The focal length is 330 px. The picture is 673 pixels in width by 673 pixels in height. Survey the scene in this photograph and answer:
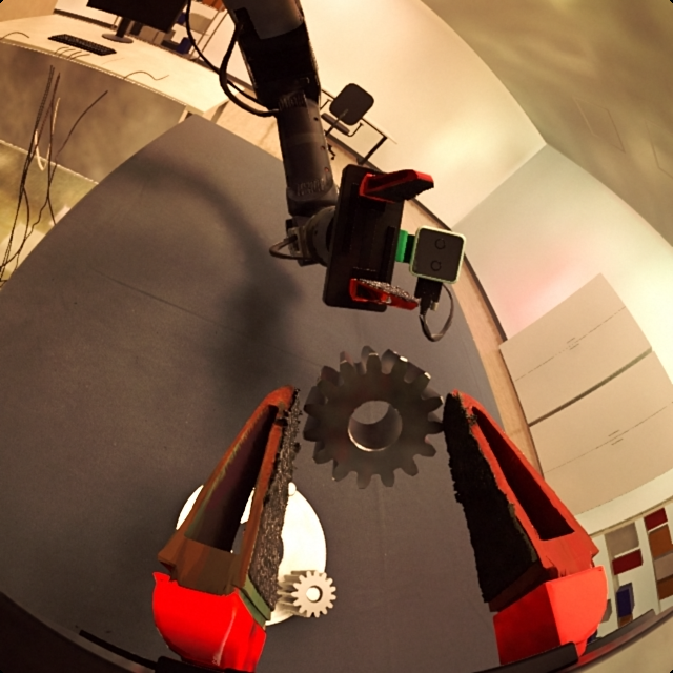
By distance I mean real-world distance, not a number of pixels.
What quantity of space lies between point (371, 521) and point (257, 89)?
20.83 inches

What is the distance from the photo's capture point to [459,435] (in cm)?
7.9

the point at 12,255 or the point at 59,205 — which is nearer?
the point at 12,255

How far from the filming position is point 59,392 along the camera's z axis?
191 mm

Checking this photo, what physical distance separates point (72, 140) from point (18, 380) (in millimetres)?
1146

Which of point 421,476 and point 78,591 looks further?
point 421,476

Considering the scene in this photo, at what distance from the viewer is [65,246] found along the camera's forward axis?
0.251 metres

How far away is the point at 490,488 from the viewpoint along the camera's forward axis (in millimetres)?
58

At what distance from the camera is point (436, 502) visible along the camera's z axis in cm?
39.6

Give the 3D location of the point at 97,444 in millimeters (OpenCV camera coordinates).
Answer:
(-184, 83, 194)

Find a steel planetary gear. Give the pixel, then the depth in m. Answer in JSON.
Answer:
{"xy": [406, 427], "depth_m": 0.091}

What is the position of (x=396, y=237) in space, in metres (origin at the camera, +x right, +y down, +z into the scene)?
(0.046, -0.076, 0.239)

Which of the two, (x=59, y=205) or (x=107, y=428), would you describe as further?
(x=59, y=205)

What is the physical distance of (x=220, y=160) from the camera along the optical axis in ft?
1.757

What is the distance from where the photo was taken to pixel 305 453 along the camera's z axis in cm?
31.8

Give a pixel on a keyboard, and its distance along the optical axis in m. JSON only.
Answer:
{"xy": [104, 51], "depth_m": 0.737}

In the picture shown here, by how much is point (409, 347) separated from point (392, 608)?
1.392 ft

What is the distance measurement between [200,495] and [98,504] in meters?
0.211

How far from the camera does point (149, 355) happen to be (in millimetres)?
266
